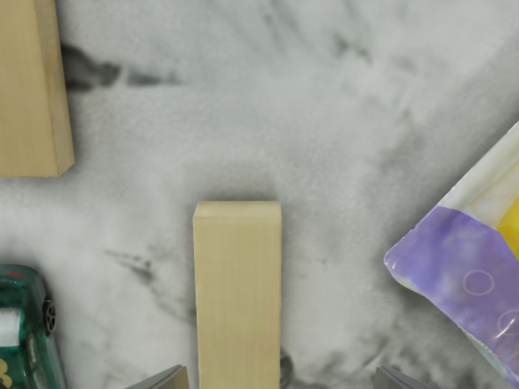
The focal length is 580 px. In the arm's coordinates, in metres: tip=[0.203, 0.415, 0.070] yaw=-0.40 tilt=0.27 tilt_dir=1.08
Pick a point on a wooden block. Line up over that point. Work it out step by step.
Wooden block: at (252, 271)
Going straight down, the gripper lands at: (279, 342)
Error right in the image ≈ -0.008 m
Error up in the image ≈ 0.024 m
Image right, in the arm's axes = (cos(yaw), sin(yaw)) = (cos(-0.40), sin(-0.40)) = (0.921, -0.389)
Image up, in the arm's axes = (-sin(yaw), cos(yaw)) = (0.389, 0.921)
Move = error right × image right + error up × image up = -0.008 × (0.921, -0.389) + 0.024 × (0.389, 0.921) = (0.002, 0.025) m
New position = tip + move = (0.203, 0.415) + (0.002, 0.025) = (0.205, 0.440) m
Distance to move = √(0.002² + 0.025²) = 0.025 m
Lined up before the move (within 0.02 m)? 0.025 ≥ 0.02, so no
